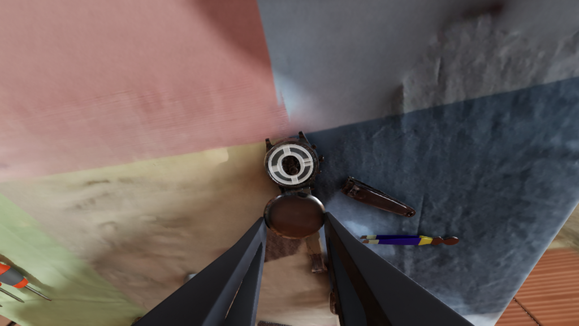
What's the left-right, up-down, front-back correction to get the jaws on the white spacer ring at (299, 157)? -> 3 millimetres to the right, 28 millimetres up, 40 millimetres forward.
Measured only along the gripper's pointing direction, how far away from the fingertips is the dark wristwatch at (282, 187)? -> 42 millimetres.
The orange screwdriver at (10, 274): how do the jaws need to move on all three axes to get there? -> 368 millimetres to the left, 146 millimetres down, 45 millimetres forward.
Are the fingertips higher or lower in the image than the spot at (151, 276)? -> Higher.
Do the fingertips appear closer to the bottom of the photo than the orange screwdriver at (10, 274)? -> No.
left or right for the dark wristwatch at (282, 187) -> Left.
